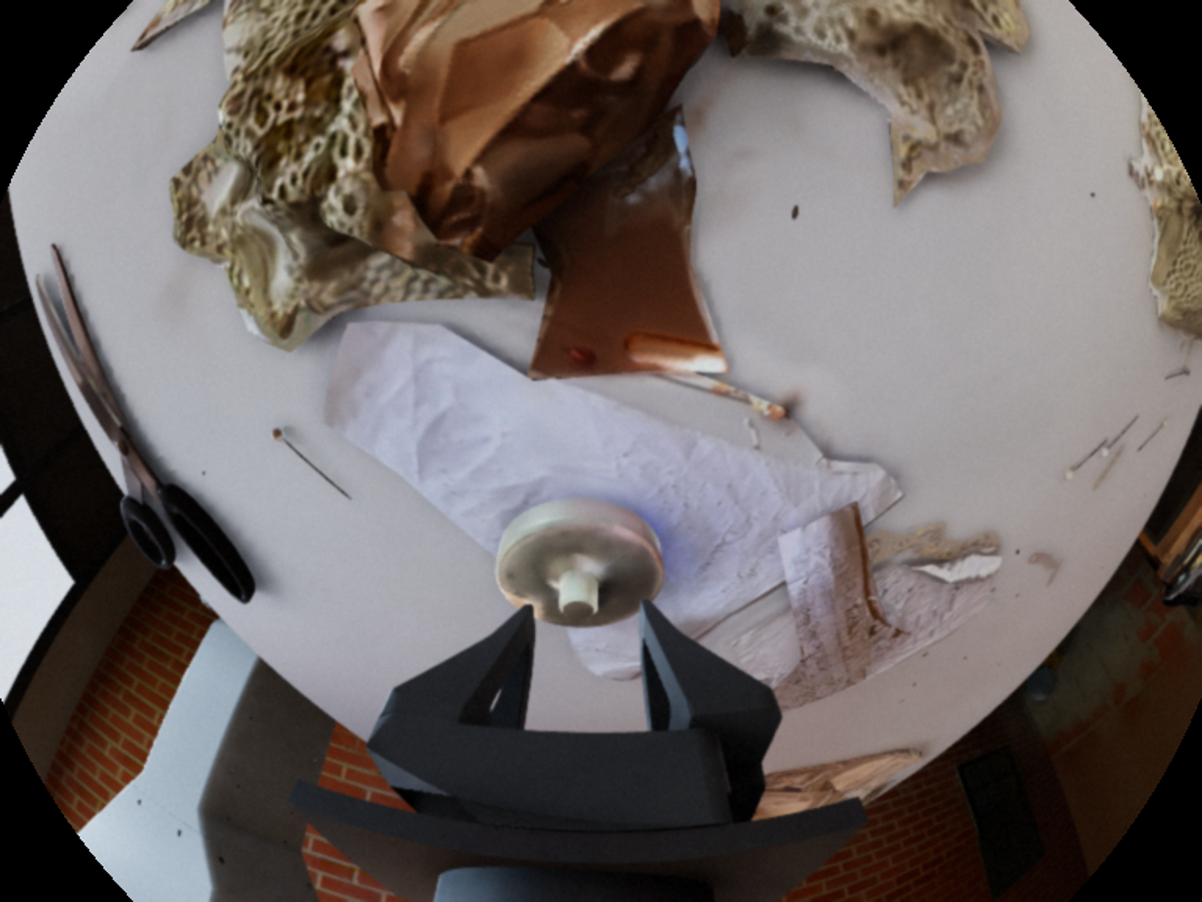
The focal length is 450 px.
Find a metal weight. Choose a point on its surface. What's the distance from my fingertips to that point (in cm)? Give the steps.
Where the fingertips would meet: at (586, 615), depth ≈ 15.5 cm
Metal weight: at (584, 558), depth ≈ 16.7 cm
Ahead = object depth − fingertip depth = 16.7 − 15.5 = 1.2 cm
Right of the fingertips ≈ -0.1 cm
Down from the fingertips ≈ -1.9 cm
Total distance = √(ahead² + right² + down²) = √(1.2² + (-0.1)² + (-1.9)²) = 2.2 cm
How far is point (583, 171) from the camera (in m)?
0.09
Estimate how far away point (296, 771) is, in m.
0.38
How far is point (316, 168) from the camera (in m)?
0.09
